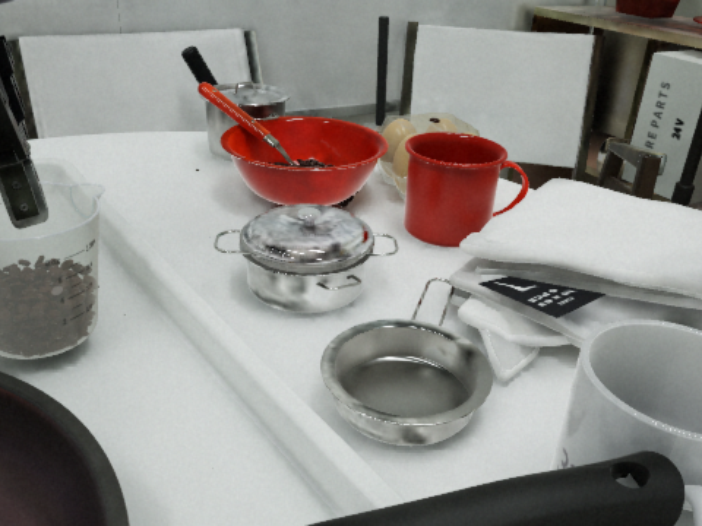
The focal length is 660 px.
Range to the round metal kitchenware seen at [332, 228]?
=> about 19.1 inches
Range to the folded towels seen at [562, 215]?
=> about 19.4 inches
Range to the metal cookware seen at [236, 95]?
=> about 28.9 inches
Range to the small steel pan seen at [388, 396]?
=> about 15.8 inches
